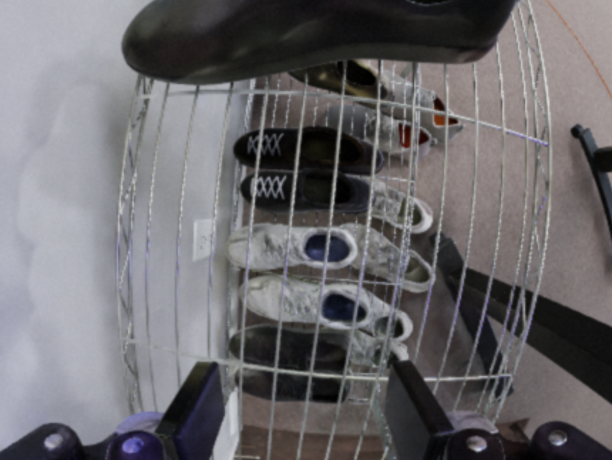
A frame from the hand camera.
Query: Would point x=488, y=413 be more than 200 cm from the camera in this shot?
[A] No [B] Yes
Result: [A]
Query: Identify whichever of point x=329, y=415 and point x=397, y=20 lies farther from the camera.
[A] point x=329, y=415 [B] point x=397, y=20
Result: [A]
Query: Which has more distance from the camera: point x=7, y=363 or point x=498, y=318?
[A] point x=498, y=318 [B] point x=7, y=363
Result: [A]
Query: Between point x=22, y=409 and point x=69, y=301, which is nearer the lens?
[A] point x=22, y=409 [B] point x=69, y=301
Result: [A]
